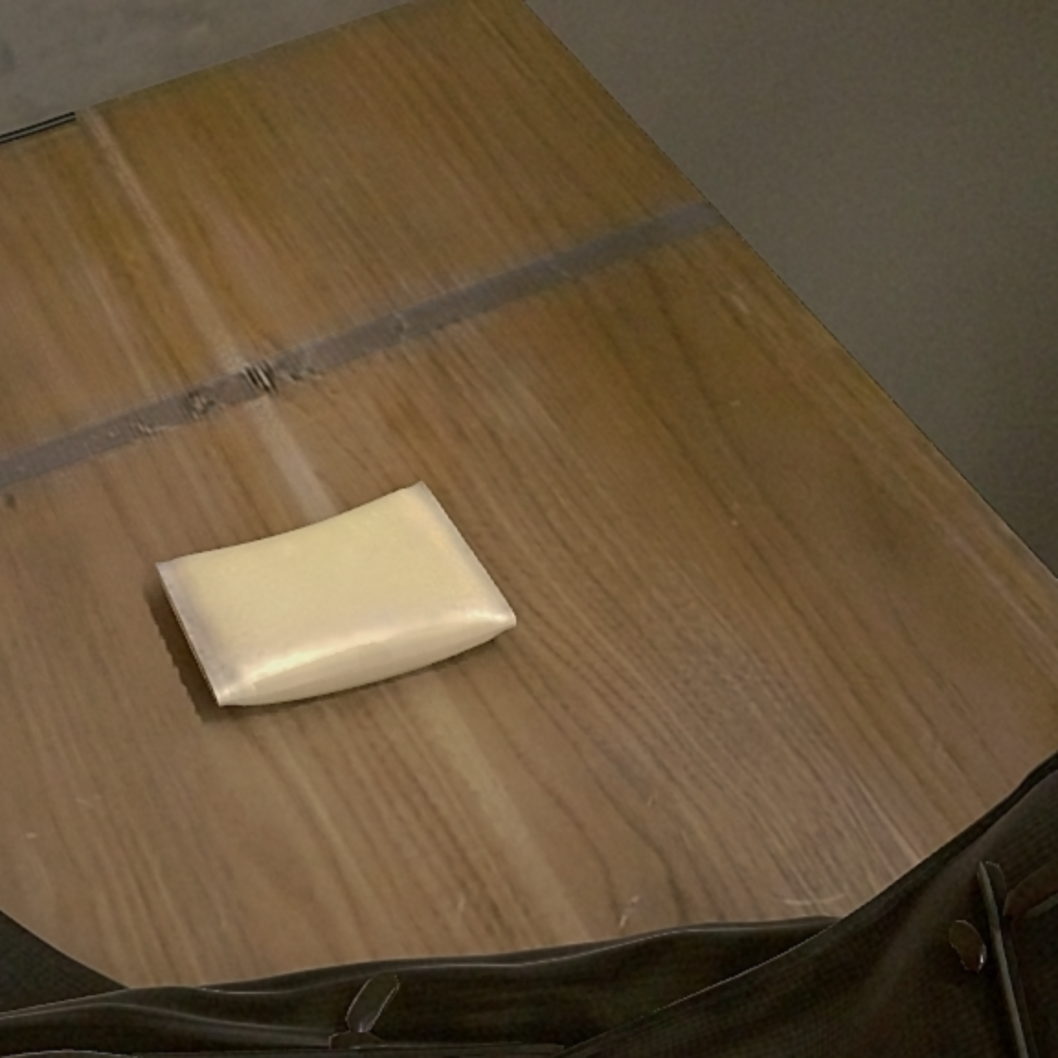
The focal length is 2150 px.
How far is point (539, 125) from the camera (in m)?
0.987
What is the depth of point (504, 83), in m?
1.014
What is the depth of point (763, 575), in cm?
78.0
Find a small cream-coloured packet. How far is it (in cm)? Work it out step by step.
Position in the image: (320, 605)
Opposite edges: (189, 645), (475, 558)
Apparent size = sqrt((475 - 189)^2 + (645 - 558)^2) = 299 px
Physical size ≈ 10.7 cm
Distance from the camera = focal length * physical size / apparent size = 2150 * 10.7 / 299 = 76.9 cm
